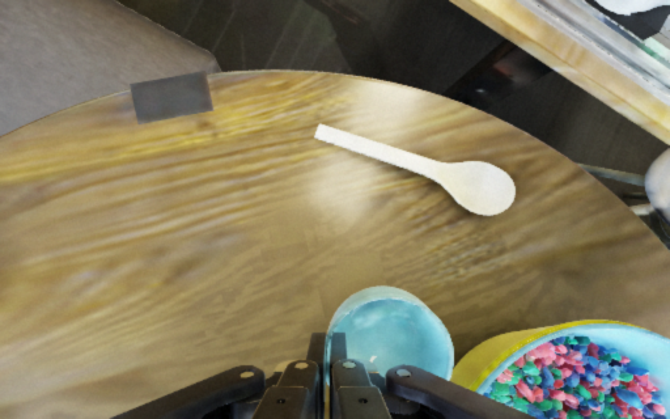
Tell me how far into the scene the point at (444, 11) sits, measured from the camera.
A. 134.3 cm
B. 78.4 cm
A.
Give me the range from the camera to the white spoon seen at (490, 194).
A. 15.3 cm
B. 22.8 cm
B.
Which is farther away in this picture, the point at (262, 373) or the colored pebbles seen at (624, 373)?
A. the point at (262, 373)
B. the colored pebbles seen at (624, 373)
B.
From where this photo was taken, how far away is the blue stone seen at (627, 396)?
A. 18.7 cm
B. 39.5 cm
A.
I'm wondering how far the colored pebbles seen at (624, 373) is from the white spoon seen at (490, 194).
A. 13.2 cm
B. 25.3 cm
A.
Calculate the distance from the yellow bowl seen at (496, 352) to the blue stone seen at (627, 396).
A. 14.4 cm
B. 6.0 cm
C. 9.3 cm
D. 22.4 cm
C.
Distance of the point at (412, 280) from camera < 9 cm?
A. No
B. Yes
A.
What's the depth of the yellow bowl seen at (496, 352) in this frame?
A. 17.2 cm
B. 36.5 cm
A.
